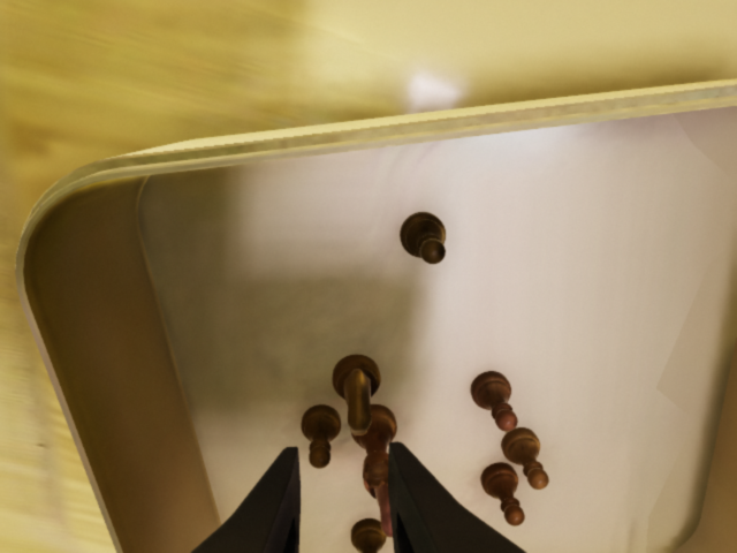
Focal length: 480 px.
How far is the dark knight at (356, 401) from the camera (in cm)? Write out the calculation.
True span ≈ 2.5 cm
Endpoints: (356, 354), (356, 435)
Apparent span = 435 - 354 = 81 px
Depth = focal length · true span / apparent span = 480 · 2.5 / 81 = 14.8 cm
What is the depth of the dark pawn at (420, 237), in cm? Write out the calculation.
True span ≈ 1.3 cm
Endpoints: (399, 237), (445, 237)
Apparent span = 445 - 399 = 46 px
Depth = focal length · true span / apparent span = 480 · 1.3 / 46 = 13.6 cm
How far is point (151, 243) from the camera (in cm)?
13.6
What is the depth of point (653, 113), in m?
0.08
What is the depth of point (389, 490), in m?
0.11
